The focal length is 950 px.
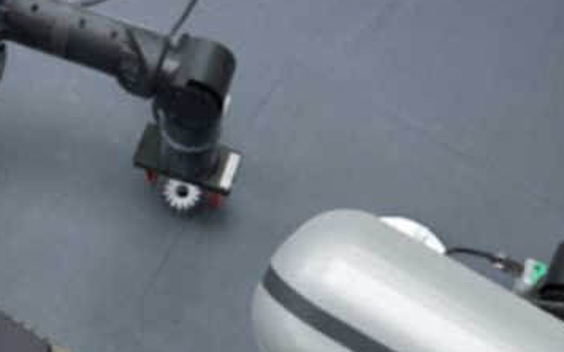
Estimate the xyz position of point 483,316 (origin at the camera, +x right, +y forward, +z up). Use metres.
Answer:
(0.091, 0.430, -0.063)

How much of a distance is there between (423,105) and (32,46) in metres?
0.513

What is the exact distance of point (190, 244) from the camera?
1.095 m

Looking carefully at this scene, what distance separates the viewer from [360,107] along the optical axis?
3.842 feet

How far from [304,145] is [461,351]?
73.9 cm

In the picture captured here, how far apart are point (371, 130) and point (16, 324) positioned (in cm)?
65.0

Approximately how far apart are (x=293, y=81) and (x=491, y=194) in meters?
0.278

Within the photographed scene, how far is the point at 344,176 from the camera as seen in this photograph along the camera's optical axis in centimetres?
113.9

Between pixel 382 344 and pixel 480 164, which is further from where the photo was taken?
pixel 480 164

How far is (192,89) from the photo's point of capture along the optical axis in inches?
33.03

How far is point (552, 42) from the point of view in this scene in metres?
1.225

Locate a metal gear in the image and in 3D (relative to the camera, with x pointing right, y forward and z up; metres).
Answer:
(170, 198), at (-0.128, 1.084, -0.026)

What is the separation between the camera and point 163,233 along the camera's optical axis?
1.096 metres

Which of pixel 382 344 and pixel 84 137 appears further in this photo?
pixel 84 137

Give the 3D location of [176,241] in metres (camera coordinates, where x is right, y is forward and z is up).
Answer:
(-0.122, 1.095, -0.076)

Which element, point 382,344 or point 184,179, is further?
point 184,179

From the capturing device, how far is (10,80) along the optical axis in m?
1.141

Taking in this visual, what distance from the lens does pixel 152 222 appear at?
1.100m
